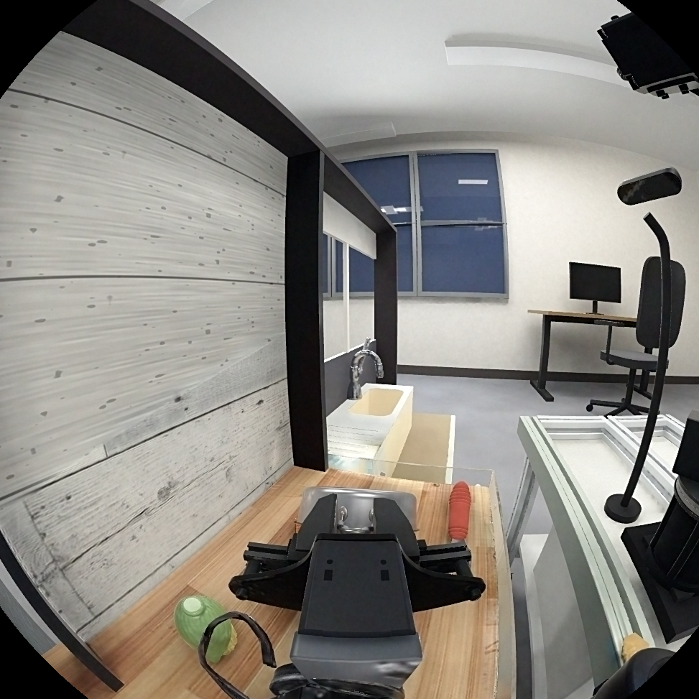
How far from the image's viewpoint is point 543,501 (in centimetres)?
88.7

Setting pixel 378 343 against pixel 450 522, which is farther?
pixel 378 343

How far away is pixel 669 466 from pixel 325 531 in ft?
1.698

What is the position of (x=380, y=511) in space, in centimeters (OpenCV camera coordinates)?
(1.5, 7.9, 13.1)

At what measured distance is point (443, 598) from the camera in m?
0.084

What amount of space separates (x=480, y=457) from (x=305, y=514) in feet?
4.460

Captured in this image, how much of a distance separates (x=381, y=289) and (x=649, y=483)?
2.331 feet

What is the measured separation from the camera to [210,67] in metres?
0.135

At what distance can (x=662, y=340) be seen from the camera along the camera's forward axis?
209 millimetres

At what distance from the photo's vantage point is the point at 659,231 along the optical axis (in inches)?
7.46

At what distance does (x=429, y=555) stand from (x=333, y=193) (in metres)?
0.487

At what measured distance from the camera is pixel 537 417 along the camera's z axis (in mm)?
518

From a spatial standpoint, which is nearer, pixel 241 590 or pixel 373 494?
pixel 241 590

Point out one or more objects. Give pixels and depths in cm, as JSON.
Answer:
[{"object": "fork", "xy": [458, 498], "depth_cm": 26.3}]

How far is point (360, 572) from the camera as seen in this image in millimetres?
68

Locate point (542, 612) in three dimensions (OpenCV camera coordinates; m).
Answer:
(0.349, 0.482, 0.319)

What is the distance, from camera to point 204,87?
6.18 inches

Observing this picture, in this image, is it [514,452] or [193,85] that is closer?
[193,85]
